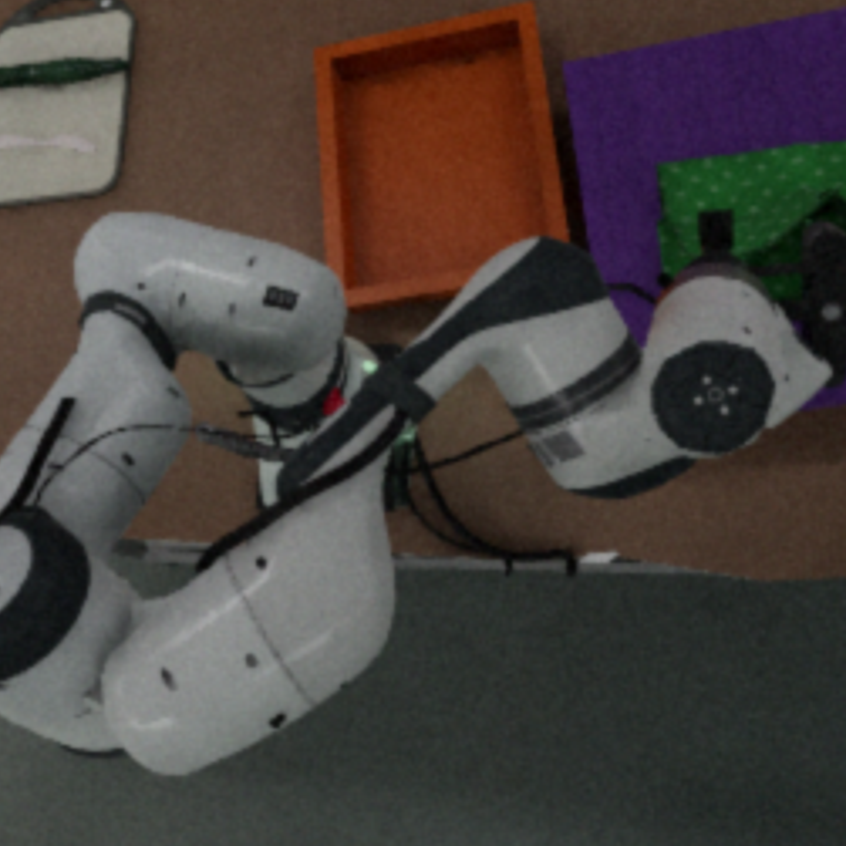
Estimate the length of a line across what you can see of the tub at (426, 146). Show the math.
Physical span ≈ 29.3 cm
Edge pixels: (320, 176), (552, 140)
Span in the image = √((552 - 320)² + (176 - 140)²) = 235 px
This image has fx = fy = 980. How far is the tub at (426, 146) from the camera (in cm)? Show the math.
Depth = focal length × physical span / span in the image = 980 × 29.3 / 235 = 122.2 cm
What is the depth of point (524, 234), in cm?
120.7
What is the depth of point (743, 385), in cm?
56.7
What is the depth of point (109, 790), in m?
1.833
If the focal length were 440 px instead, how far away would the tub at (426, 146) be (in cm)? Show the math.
Depth = focal length × physical span / span in the image = 440 × 29.3 / 235 = 54.9 cm
